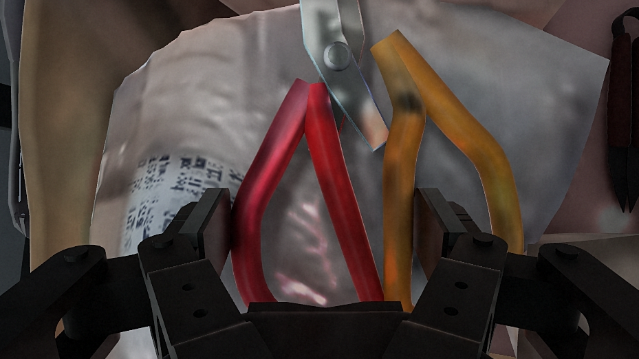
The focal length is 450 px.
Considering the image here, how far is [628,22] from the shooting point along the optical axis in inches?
9.15

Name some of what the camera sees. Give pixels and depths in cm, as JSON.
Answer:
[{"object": "dark red thread snips", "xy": [626, 78], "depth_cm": 22.2}]

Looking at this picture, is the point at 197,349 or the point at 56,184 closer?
the point at 197,349

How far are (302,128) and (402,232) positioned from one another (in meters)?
0.049

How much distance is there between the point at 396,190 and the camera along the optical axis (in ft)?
0.489

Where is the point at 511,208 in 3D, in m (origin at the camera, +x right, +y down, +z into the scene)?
(0.064, 0.010, 0.149)

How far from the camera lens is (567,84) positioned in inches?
6.73

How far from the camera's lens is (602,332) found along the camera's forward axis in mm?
86

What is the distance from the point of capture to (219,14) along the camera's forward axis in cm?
34.4

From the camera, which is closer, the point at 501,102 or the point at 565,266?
the point at 565,266

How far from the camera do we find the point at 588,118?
0.171m

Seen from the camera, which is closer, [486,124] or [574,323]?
[574,323]

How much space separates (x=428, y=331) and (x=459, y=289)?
18 millimetres

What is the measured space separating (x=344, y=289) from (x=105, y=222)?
0.353 feet

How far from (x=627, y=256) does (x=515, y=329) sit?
0.046 meters

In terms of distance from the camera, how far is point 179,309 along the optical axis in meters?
0.078

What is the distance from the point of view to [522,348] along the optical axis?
150mm

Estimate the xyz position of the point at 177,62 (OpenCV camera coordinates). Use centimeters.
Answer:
(-6.2, -5.1, 19.6)
